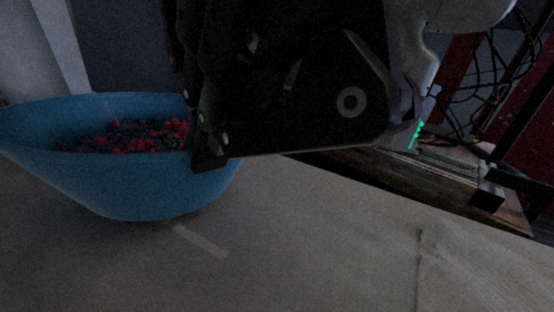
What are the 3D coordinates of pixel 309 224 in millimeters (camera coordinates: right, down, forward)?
(31, 65, 180)

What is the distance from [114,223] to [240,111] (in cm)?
14.7

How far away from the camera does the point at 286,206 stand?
199 millimetres

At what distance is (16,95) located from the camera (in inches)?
8.48

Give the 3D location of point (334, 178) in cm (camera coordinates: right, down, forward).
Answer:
(8.2, 3.3, 27.4)

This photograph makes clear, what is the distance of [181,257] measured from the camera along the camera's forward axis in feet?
0.43

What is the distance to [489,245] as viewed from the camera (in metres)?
0.18

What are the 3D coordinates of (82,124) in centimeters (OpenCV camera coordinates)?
(-17.8, -2.9, 17.6)

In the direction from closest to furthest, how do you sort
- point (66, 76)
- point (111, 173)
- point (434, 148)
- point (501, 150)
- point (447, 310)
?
point (111, 173)
point (447, 310)
point (66, 76)
point (501, 150)
point (434, 148)

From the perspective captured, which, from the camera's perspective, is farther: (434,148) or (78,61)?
(434,148)

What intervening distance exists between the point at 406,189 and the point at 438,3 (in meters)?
0.39

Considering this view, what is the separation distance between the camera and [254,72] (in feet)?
0.22

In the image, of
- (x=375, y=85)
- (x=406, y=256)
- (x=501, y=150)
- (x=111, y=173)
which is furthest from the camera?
(x=501, y=150)

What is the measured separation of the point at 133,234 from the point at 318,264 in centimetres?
13.9

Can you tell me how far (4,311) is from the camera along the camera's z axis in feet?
0.30

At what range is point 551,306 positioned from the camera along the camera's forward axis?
0.459 ft

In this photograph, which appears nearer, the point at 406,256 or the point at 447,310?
the point at 447,310

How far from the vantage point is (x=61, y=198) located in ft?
0.53

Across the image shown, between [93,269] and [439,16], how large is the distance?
648 mm

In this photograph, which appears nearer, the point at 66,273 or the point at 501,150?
the point at 66,273

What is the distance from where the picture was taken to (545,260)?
18.9 centimetres

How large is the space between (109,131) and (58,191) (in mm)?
66

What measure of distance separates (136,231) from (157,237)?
0.02 metres
